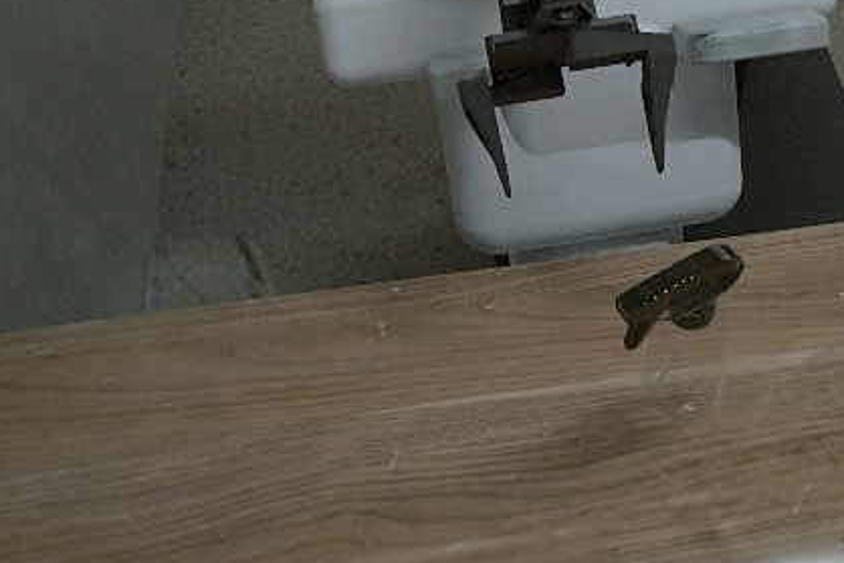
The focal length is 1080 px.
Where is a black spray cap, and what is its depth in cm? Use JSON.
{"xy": [699, 279], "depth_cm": 65.7}
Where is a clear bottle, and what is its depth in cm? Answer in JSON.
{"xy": [673, 390], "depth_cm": 73.6}
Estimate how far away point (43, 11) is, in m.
1.601
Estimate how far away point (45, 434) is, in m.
0.793
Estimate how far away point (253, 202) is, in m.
1.979
